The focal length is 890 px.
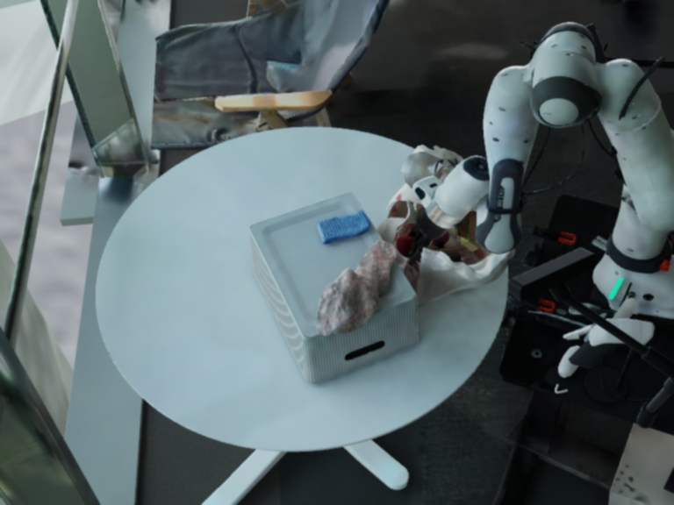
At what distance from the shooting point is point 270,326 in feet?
6.82

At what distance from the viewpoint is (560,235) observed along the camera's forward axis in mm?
2179

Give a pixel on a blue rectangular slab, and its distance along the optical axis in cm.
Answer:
(351, 227), 203.5 cm

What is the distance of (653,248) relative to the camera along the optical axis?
1.90 metres

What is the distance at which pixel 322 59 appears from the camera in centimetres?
315.5

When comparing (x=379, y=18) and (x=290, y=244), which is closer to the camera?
(x=290, y=244)

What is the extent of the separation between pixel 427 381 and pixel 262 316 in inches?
16.45

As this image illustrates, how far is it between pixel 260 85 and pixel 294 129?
0.84m

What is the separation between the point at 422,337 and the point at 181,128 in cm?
148.0

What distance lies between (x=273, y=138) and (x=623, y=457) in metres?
1.33

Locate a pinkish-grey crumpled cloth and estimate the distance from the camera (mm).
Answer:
[361,293], 1864 mm

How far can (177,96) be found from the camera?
326.0cm

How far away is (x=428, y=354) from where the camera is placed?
6.606 ft

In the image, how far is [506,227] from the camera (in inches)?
73.65

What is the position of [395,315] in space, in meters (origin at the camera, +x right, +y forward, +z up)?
(0.126, 1.927, -0.135)

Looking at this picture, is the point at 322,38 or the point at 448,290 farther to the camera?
the point at 322,38

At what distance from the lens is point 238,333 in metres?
2.07

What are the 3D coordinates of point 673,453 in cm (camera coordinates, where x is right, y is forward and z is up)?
(94.9, 251.8, -56.8)

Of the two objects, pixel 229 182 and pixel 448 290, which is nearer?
pixel 448 290
